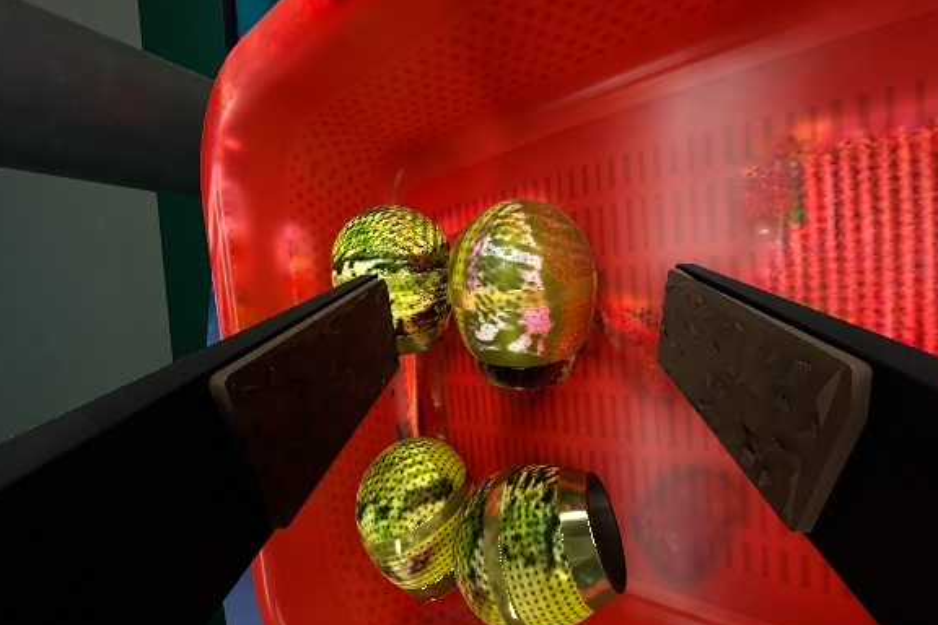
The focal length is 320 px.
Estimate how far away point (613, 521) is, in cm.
13.4
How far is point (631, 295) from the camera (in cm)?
12.9
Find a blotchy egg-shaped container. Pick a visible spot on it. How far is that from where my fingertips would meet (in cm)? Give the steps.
Where the fingertips would meet: pixel (525, 321), depth ≈ 8.1 cm
Blotchy egg-shaped container: pixel (494, 287), depth ≈ 9.6 cm
Ahead = object depth - fingertip depth = 9.6 - 8.1 = 1.5 cm
Right of the fingertips ≈ -0.9 cm
Down from the fingertips ≈ -0.9 cm
Distance = sqrt(ahead^2 + right^2 + down^2) = sqrt(1.5^2 + (-0.9)^2 + (-0.9)^2) = 2.0 cm
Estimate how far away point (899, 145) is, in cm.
9.2
